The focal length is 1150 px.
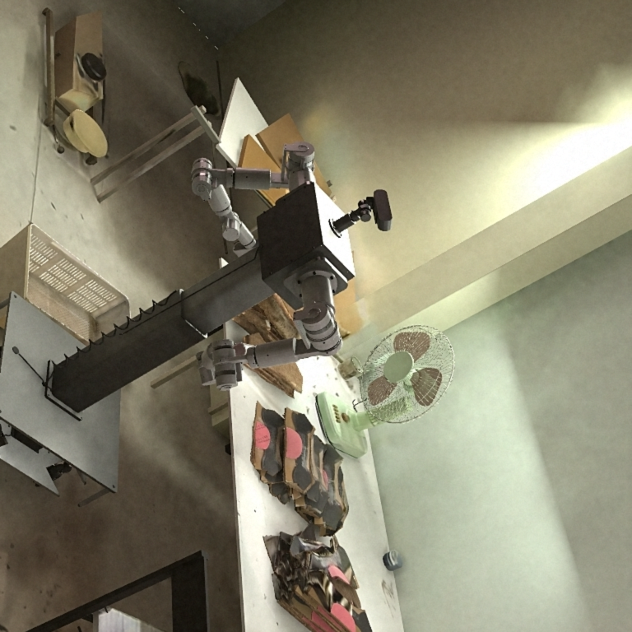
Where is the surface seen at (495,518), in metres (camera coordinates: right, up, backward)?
(0.690, -0.775, -4.420)

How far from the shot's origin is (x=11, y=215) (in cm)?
483.6

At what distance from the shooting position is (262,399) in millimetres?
4321

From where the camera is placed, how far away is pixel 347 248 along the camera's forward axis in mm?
3633

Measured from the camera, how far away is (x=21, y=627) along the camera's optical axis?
3712 millimetres

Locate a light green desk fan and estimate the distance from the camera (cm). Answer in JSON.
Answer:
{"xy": [348, 425], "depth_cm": 473.0}

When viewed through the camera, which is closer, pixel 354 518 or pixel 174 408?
pixel 354 518

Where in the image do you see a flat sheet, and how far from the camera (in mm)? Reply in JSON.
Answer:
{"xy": [267, 429], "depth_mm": 4165}

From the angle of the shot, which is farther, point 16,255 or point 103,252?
point 103,252

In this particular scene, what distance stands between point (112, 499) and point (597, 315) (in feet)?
6.78

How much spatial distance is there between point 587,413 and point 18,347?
213.7 centimetres

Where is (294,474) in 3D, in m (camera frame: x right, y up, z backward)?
(-0.077, -0.560, -4.069)

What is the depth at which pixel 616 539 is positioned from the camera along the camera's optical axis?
4.07m

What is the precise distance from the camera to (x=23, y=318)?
402.9 centimetres

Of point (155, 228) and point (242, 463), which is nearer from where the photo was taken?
point (242, 463)

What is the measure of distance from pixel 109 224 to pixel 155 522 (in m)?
1.58

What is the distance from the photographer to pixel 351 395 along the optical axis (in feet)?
16.72

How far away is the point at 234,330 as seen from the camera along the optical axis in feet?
14.44

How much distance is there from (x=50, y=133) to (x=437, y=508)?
2.54 meters
